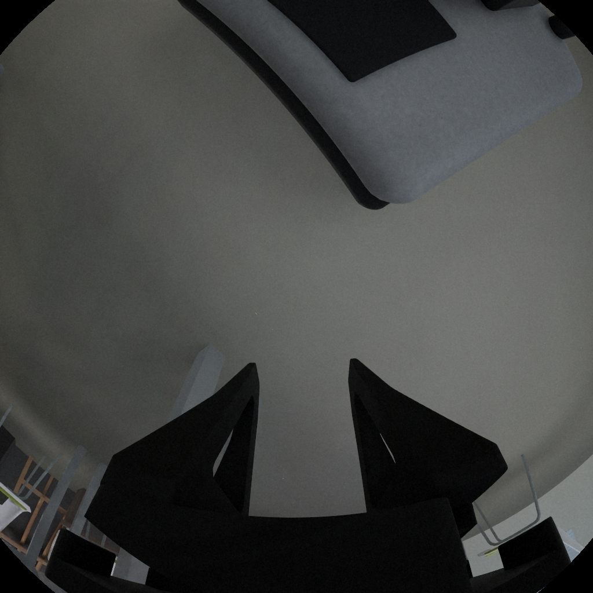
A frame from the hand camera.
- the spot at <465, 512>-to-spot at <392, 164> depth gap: 176 mm
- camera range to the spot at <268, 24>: 154 mm
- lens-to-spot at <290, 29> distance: 155 mm
